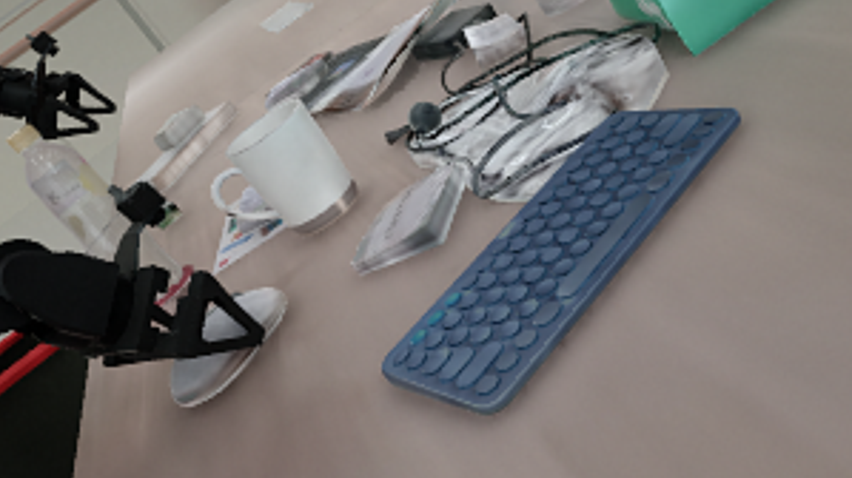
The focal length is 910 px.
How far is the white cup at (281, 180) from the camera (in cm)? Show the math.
Actual size ≈ 12.0 cm
Opposite edges: (228, 216), (333, 146)
Size in pixels = √((333 - 228)² + (216 - 146)²) = 126 px
Depth = focal length · actual size / size in pixels = 910 · 12.0 / 126 = 86.7 cm
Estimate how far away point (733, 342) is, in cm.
44.1
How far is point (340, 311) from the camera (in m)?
0.728
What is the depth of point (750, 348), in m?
0.432
